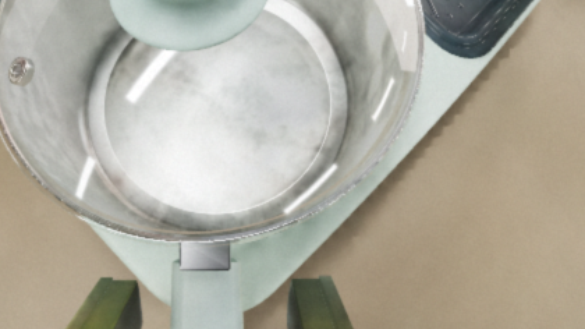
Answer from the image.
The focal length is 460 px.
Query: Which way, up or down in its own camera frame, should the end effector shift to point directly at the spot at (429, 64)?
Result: up
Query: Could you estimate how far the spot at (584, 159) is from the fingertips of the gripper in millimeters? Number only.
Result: 298
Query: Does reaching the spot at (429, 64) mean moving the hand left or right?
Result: right
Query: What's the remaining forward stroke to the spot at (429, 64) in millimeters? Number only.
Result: 84
